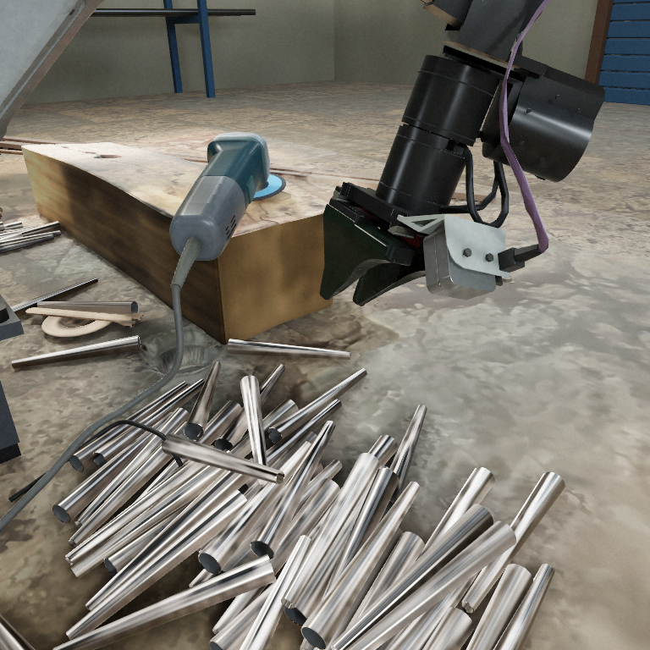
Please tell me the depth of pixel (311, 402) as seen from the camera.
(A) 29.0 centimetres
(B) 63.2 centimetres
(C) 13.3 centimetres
(B)
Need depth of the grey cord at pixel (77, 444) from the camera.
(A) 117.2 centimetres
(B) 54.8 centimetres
(B)
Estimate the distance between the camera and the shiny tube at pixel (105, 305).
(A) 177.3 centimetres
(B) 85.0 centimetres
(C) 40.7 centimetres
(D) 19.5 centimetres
(B)
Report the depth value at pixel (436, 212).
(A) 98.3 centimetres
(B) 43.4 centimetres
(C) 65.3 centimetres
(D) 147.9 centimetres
(B)
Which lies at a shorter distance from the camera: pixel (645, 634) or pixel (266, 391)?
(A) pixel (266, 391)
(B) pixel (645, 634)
(B)
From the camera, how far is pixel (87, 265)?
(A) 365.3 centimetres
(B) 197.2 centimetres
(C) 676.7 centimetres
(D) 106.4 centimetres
(D)
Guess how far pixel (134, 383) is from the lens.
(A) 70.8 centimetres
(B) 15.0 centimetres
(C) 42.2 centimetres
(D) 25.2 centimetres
(A)
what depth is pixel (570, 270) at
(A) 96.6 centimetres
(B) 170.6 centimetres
(A)
